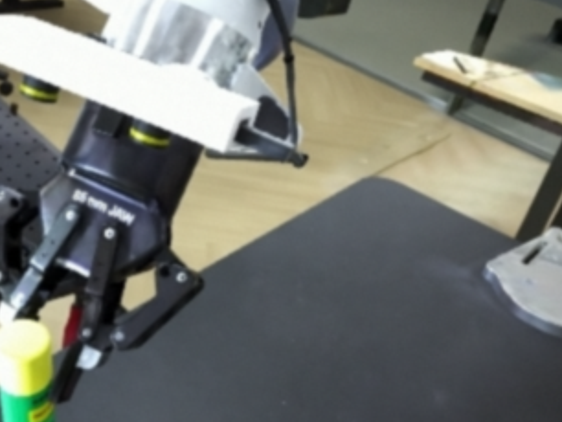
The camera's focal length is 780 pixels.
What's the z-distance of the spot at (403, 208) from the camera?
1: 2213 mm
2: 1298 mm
2

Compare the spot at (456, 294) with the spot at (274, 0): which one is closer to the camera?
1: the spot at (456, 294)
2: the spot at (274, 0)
2

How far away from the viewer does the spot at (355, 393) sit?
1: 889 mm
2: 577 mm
1

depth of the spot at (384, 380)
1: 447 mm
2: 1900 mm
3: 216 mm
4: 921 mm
4

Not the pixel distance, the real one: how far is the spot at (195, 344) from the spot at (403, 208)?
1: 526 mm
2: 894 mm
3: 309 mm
1

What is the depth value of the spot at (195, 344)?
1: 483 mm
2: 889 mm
2

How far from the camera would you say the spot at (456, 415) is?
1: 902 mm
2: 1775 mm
1

